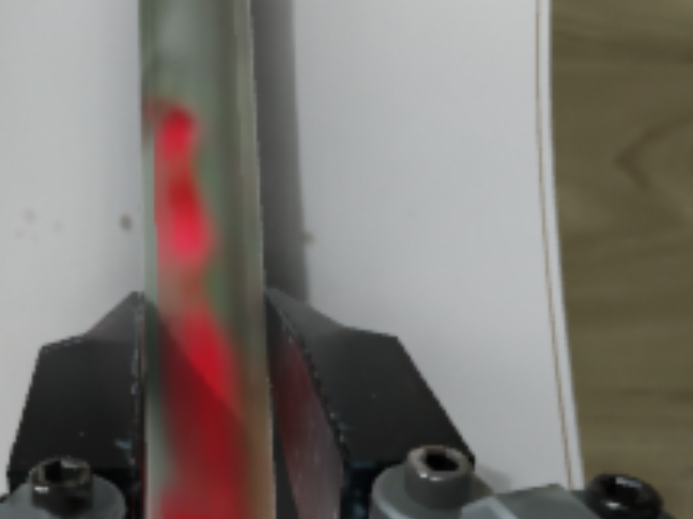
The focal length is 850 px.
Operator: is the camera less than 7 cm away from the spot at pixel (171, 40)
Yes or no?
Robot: No.
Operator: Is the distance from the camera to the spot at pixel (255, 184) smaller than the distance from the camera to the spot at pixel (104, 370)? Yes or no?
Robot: No.
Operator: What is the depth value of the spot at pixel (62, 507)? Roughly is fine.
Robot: About 6 cm.
